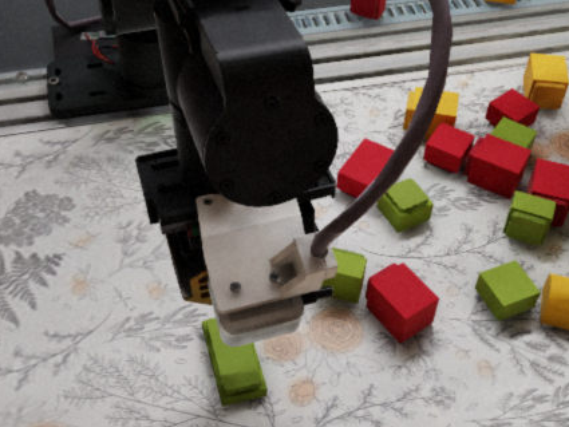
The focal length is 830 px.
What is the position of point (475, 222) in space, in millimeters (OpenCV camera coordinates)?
(155, 7, 674)

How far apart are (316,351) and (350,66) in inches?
12.74

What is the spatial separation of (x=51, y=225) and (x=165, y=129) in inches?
5.50

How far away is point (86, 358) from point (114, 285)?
0.063 metres

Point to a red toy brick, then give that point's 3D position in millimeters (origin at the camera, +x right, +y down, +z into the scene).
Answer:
(388, 305), at (73, 65, 586)

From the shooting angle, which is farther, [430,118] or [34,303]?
[34,303]

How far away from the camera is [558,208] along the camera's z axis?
2.141 ft

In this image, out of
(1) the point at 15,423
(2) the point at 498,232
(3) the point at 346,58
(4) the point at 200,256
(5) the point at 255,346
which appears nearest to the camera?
(4) the point at 200,256

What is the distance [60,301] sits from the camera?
0.615 m

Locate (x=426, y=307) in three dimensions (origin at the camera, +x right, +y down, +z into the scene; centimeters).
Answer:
(9.9, 6.5, 58.2)

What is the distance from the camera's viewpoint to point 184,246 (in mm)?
452

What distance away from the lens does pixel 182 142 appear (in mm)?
425

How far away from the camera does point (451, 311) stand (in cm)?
61.8

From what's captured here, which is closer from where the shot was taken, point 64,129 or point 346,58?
point 64,129

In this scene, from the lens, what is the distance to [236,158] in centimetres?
33.1

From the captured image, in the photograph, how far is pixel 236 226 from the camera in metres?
0.415

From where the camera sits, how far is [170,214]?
1.420 feet

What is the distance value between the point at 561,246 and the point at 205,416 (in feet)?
1.017
